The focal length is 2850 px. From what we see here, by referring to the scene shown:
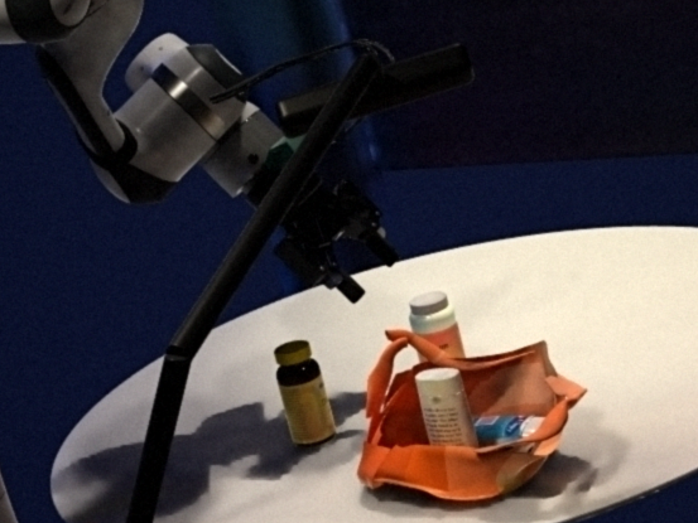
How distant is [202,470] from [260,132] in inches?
14.47

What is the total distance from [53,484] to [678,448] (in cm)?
72.2

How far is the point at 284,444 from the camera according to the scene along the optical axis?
307.8 centimetres

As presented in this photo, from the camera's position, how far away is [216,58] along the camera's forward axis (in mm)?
2963

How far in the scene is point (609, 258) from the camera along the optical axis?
3.398 metres

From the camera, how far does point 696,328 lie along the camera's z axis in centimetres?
311.3

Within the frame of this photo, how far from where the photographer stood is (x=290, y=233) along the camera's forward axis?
3.027 meters

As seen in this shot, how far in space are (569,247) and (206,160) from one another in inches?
23.64

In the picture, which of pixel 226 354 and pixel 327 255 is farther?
pixel 226 354

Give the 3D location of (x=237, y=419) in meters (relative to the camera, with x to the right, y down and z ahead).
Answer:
(-0.124, 0.176, 3.184)

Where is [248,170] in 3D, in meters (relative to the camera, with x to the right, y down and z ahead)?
(-0.107, -0.097, 3.037)

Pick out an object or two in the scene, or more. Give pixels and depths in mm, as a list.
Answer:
- orange bag (495,388): 2949 mm
- bottle (303,391): 3024 mm

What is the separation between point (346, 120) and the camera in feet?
8.139

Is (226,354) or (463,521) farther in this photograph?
(226,354)

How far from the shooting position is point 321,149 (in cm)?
236.6

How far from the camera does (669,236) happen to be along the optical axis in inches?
134.79

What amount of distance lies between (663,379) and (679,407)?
0.086 meters

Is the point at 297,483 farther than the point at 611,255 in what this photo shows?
No
